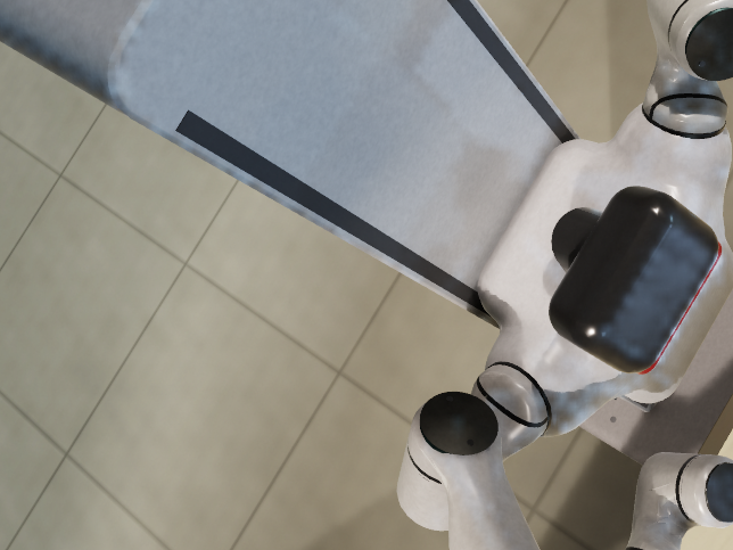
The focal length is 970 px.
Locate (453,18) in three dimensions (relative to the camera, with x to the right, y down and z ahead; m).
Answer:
(0.069, -0.204, 0.763)

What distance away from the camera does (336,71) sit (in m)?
0.692

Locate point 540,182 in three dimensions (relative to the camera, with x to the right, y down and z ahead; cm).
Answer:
(17.5, -9.3, 96.2)

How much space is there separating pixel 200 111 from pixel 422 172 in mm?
258

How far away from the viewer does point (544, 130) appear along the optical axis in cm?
95.4

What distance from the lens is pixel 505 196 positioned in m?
0.956

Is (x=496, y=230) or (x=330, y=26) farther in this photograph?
(x=496, y=230)

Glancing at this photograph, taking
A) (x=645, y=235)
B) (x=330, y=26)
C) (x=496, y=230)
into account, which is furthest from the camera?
(x=496, y=230)

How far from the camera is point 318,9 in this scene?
652mm

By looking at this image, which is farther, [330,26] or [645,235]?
[645,235]

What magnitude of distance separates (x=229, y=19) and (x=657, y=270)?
1.273 feet

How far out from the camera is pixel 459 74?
803mm

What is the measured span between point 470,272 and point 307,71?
1.185ft

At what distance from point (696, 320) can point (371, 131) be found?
45.8 centimetres

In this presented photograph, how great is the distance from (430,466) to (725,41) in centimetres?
44.9

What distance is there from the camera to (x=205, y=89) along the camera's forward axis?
24.18 inches

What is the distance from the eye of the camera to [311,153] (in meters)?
0.713

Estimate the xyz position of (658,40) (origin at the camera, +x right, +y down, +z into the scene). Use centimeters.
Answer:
(28.0, -22.6, 90.1)

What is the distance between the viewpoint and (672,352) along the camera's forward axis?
98.8 cm

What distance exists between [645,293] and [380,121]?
0.833ft

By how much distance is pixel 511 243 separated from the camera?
956 millimetres

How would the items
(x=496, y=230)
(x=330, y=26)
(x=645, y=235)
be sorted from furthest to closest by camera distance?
(x=496, y=230), (x=645, y=235), (x=330, y=26)
